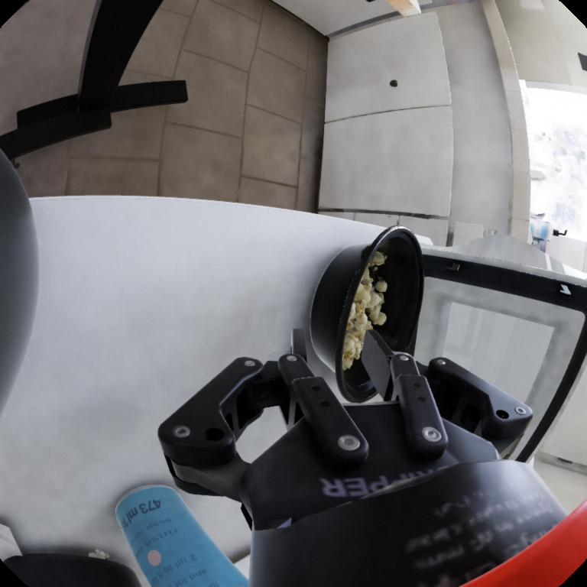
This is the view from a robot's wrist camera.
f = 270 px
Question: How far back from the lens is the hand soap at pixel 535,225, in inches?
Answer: 27.6 in.

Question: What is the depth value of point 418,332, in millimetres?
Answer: 392 mm.

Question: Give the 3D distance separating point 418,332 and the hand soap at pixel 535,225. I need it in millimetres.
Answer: 821 mm.

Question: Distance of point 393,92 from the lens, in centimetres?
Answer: 85.7 cm.

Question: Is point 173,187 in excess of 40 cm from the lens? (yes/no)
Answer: Yes.

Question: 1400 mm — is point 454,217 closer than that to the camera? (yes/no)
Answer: Yes.

